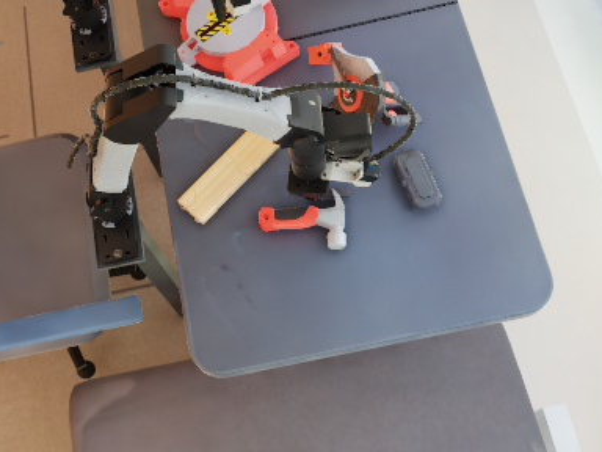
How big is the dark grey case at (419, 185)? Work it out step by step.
Actual size ≈ 11.2 cm
Opposite edges: (406, 150), (428, 208)
Apparent size = √((428 - 406)² + (208 - 150)²) = 62 px
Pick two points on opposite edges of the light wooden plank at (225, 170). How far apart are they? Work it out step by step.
Actual size ≈ 6.6 cm
Opposite edges: (216, 161), (241, 186)
Apparent size = √((241 - 216)² + (186 - 161)²) = 35 px
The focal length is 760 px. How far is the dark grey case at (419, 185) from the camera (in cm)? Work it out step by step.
Depth = focal length · actual size / apparent size = 760 · 11.2 / 62 = 137.3 cm
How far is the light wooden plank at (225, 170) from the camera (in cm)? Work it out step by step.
Depth = focal length · actual size / apparent size = 760 · 6.6 / 35 = 143.3 cm
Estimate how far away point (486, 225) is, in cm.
128.9
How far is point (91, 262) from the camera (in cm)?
164.6
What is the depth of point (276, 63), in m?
1.43
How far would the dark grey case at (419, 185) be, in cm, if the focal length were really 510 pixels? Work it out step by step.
Depth = focal length · actual size / apparent size = 510 · 11.2 / 62 = 92.1 cm
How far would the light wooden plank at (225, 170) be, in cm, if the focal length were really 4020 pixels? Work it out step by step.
Depth = focal length · actual size / apparent size = 4020 · 6.6 / 35 = 758.1 cm
